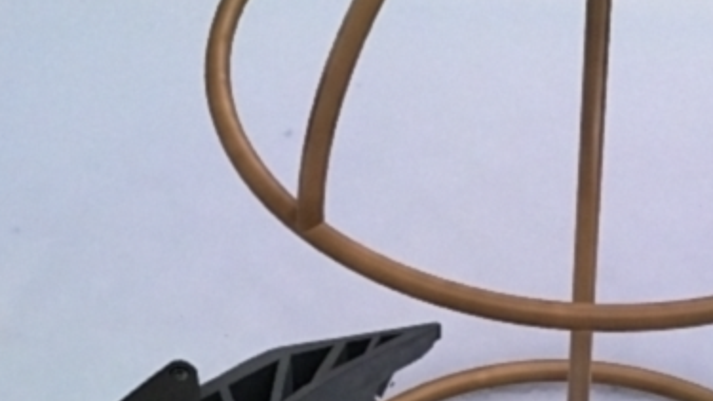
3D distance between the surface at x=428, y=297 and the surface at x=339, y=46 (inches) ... 2.0
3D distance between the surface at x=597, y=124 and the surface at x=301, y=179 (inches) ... 3.3
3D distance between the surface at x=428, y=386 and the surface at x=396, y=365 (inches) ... 4.8
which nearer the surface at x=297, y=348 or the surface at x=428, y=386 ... surface at x=297, y=348
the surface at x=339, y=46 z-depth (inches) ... 17.3
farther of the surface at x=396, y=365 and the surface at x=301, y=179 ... surface at x=396, y=365
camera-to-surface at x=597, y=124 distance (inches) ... 20.1
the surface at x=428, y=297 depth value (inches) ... 17.6
